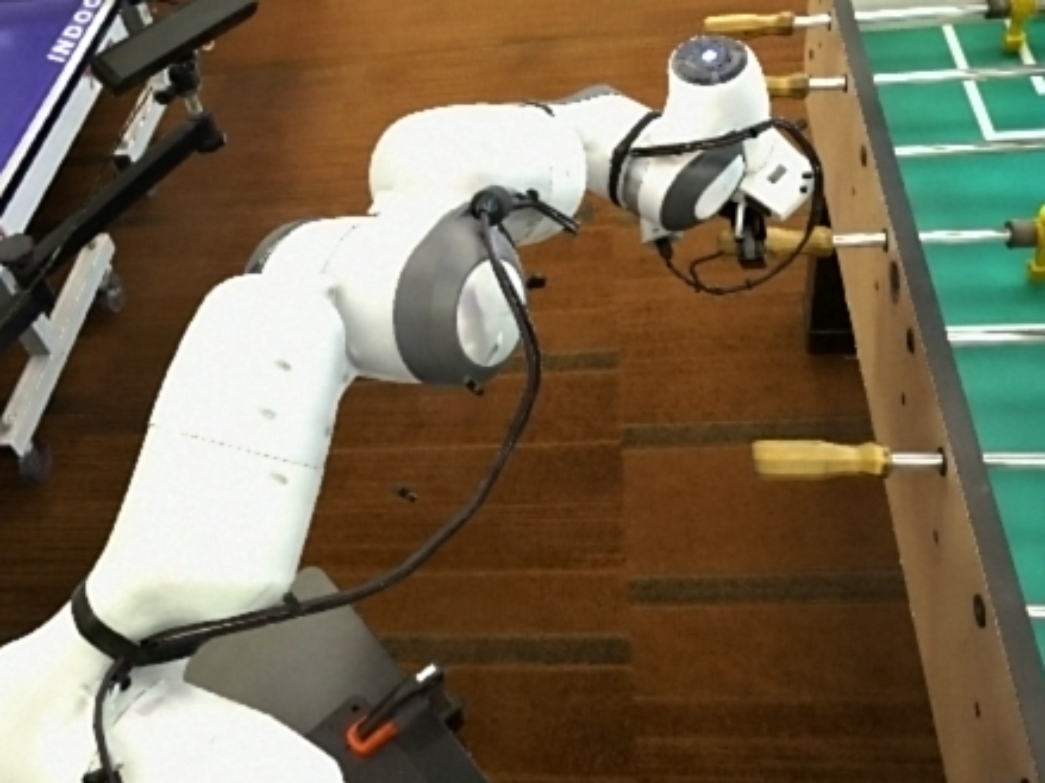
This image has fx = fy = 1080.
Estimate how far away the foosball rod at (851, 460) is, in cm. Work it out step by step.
True size ≈ 17.2 cm
Opposite edges: (752, 460), (942, 460)
Apparent size = 942 − 752 = 190 px
Depth = focal length × true size ÷ apparent size = 1080 × 17.2 ÷ 190 = 97.8 cm
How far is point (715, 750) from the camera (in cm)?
164.1
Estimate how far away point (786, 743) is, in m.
1.631
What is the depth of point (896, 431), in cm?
121.6
